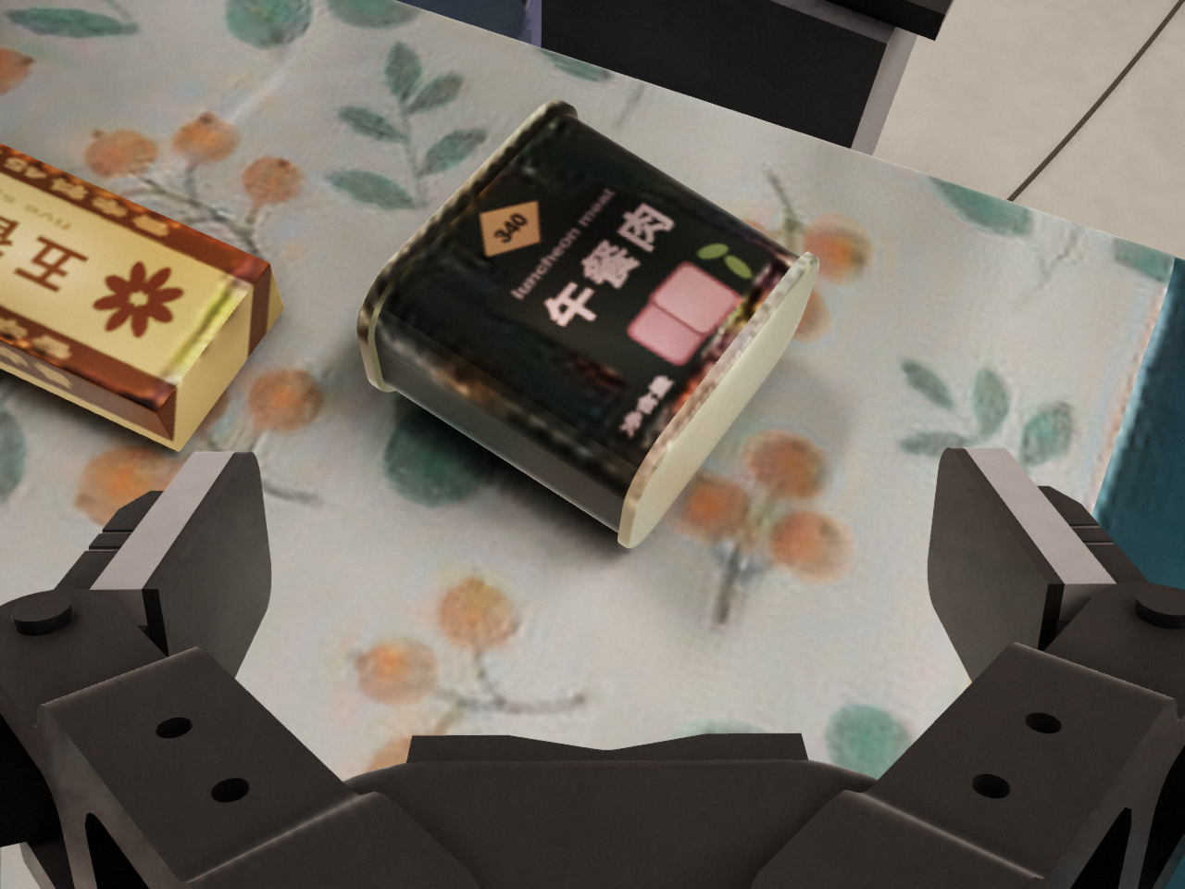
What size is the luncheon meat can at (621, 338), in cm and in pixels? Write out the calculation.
Real size: about 10.0 cm
Edges: (431, 216), (739, 413)
Apparent size = sqrt((739 - 431)^2 + (413 - 216)^2) = 366 px
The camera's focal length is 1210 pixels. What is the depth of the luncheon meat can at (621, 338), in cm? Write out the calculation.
Depth = focal length * real size / apparent size = 1210 * 10.0 / 366 = 33.1 cm
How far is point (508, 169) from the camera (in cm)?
33.3
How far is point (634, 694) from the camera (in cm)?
32.3
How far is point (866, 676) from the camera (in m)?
0.328
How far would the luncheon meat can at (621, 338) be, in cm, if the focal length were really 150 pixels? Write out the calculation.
Depth = focal length * real size / apparent size = 150 * 10.0 / 366 = 4.1 cm
